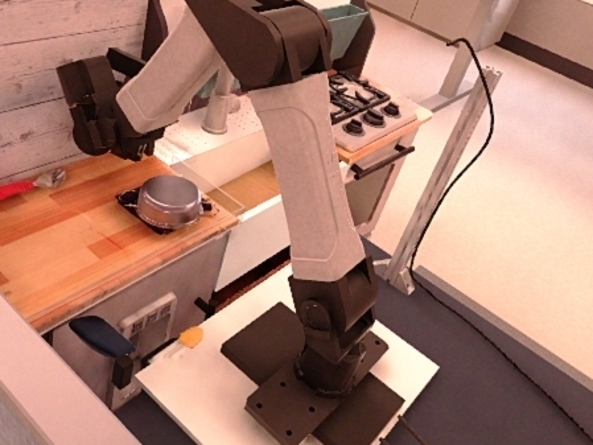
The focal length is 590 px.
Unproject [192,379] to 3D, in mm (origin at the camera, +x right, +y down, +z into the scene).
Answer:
(-115, 172, 655)

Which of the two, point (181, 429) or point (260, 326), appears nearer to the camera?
point (181, 429)

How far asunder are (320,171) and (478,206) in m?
1.764

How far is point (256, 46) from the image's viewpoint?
508 mm

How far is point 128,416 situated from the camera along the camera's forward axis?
60.9cm

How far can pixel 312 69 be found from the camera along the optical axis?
0.562 metres

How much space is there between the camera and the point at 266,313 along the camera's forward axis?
2.429 ft

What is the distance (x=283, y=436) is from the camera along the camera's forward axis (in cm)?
60.4

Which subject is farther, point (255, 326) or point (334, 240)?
point (255, 326)

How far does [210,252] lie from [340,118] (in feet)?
1.517

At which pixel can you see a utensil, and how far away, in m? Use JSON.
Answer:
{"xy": [13, 188], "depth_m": 0.796}

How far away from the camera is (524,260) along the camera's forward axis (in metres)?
2.002

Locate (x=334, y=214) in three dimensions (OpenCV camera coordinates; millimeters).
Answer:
(37, -8, 574)

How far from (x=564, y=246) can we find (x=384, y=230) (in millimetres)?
691

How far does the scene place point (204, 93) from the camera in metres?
1.062

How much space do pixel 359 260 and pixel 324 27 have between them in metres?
0.233

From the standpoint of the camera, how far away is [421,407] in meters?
0.726

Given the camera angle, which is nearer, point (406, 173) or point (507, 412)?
point (507, 412)

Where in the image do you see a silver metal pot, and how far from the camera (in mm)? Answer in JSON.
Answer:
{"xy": [163, 202], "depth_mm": 806}
